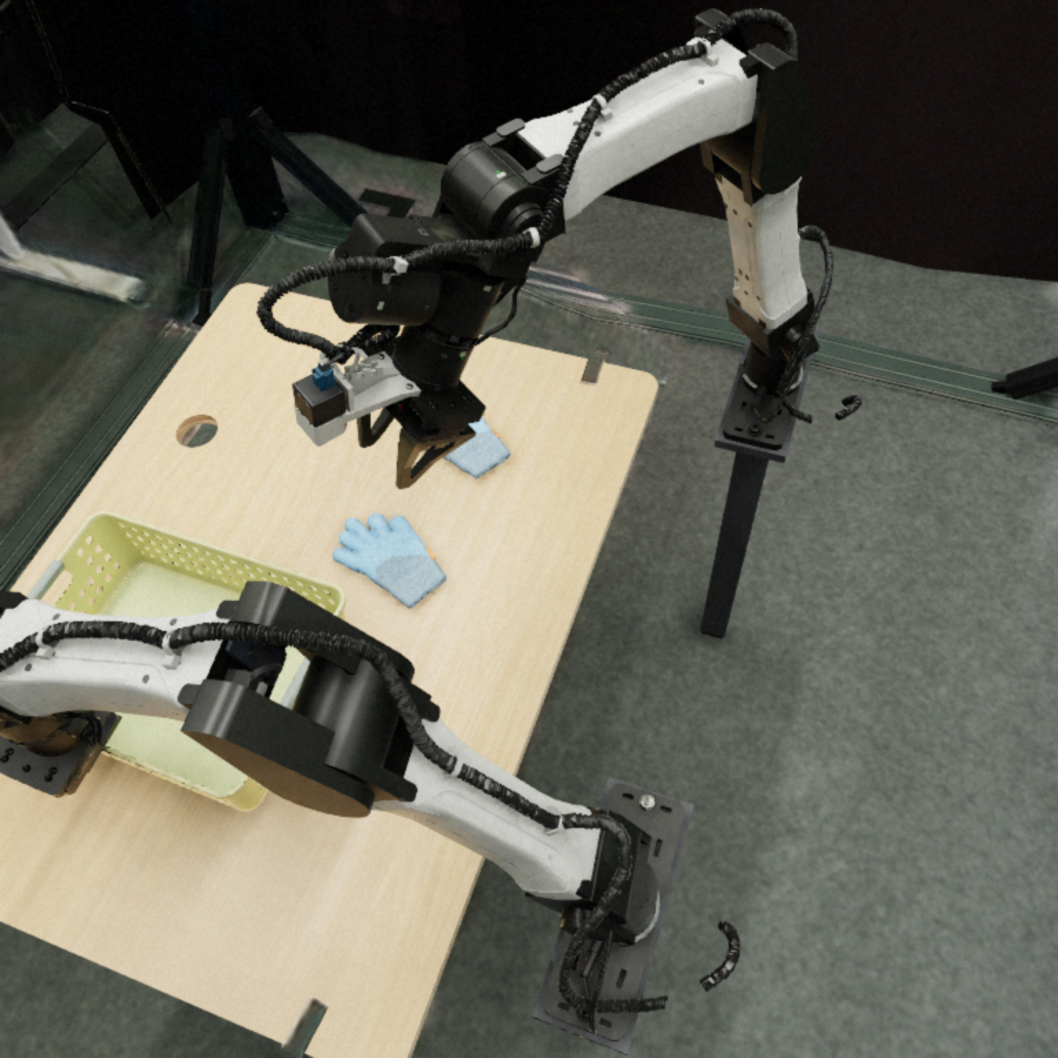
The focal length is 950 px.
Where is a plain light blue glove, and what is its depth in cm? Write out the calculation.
Location: (396, 561)
Edges: (374, 583), (411, 526)
Apparent size = √((411 − 374)² + (583 − 526)²) = 68 px
True size ≈ 7.8 cm
Distance = focal length × true size / apparent size = 950 × 7.8 / 68 = 109.0 cm
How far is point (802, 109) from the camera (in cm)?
73.3
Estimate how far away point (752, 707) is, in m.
1.567
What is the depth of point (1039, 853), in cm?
141.6
